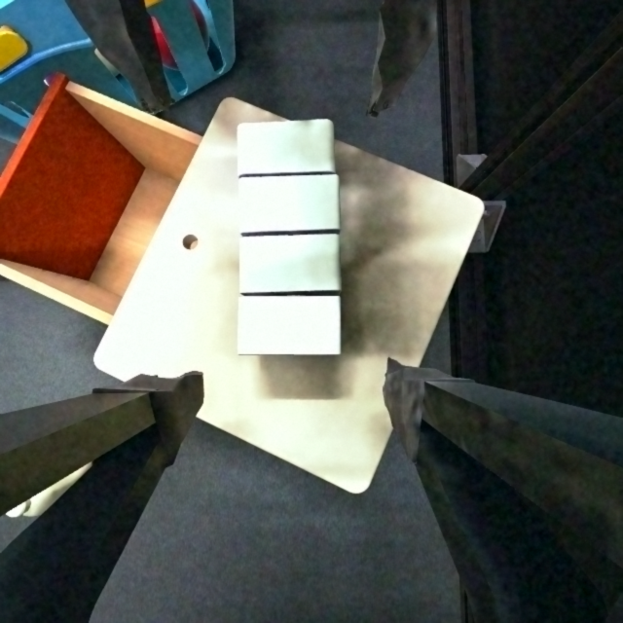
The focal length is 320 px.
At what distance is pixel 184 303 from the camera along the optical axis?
152mm

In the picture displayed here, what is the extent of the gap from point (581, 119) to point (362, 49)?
21.0cm

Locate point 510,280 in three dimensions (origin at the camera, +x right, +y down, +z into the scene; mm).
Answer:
(136, -21, 216)

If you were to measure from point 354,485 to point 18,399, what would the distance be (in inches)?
11.06

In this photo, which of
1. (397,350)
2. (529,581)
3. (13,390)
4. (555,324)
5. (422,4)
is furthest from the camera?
(13,390)

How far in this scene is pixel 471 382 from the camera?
0.255 ft

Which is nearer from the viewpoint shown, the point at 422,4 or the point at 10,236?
the point at 422,4

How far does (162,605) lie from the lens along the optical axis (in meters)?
0.24

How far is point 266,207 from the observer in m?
0.12

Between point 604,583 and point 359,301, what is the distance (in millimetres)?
171

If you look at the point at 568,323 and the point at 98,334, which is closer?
the point at 568,323

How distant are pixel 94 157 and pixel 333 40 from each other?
0.22m

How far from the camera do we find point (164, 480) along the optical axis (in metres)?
0.25

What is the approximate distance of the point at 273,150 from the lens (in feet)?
0.39

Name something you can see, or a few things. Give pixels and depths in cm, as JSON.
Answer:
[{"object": "white block", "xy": [260, 145], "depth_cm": 11.8}]

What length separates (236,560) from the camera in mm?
242

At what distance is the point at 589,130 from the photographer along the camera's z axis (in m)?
0.14

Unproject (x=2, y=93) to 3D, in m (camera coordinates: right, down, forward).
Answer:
(-0.178, -0.125, 0.183)
